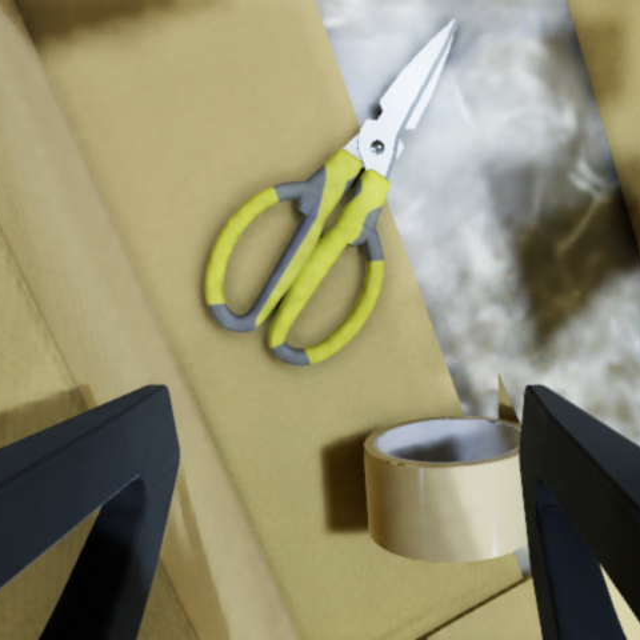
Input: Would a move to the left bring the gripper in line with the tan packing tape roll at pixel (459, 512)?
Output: no
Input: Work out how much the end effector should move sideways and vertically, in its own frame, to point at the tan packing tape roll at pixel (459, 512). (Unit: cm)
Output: 3.3 right, 18.0 down
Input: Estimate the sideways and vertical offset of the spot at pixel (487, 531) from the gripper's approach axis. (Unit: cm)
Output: 4.7 right, 19.0 down
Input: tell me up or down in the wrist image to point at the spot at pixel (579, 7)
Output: up
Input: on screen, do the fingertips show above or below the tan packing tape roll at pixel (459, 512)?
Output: above
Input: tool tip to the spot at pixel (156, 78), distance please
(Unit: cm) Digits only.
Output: 31.4
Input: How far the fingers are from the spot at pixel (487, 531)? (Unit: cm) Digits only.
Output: 25.7
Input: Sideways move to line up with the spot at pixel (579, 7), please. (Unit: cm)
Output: 10.7 right
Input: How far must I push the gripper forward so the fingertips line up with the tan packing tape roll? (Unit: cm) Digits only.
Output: 16.9
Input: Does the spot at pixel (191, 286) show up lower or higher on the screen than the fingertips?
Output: higher
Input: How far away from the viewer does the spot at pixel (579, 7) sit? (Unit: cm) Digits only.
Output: 42.5
